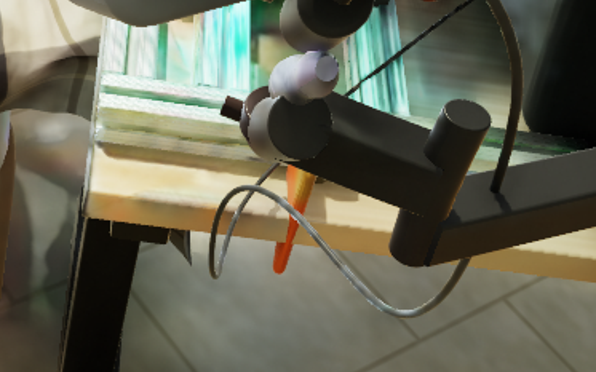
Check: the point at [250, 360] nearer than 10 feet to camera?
yes
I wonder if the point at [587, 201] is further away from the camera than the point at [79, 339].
no
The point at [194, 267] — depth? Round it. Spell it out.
six feet
